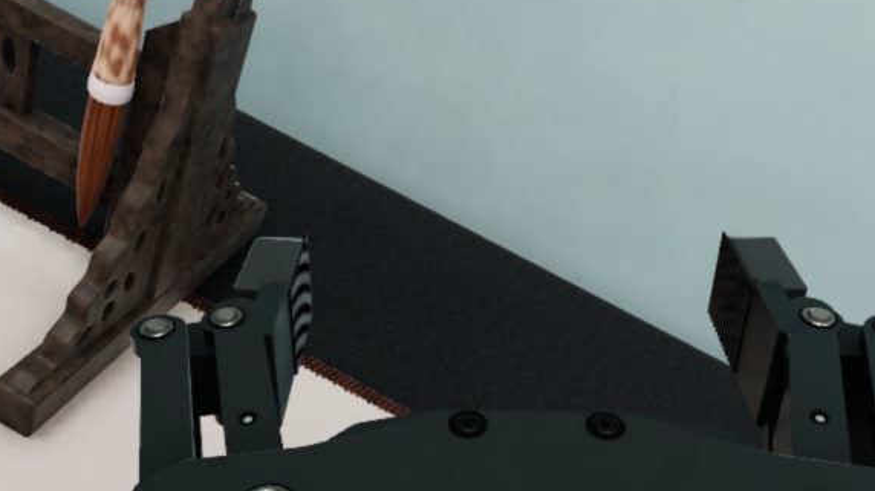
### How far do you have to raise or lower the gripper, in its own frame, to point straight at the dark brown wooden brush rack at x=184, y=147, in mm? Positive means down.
+35

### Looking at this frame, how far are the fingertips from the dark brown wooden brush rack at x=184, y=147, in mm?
162

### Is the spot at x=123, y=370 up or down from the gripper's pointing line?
down

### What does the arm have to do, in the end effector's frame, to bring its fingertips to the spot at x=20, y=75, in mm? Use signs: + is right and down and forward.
(-158, +22, +156)

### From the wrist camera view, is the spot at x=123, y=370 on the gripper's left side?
Yes

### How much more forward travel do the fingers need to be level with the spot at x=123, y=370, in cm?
11.3

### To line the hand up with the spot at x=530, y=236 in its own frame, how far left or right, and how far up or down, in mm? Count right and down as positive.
(+29, +165)

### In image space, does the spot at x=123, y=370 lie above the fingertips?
No

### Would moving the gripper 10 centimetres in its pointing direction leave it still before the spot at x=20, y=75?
Yes

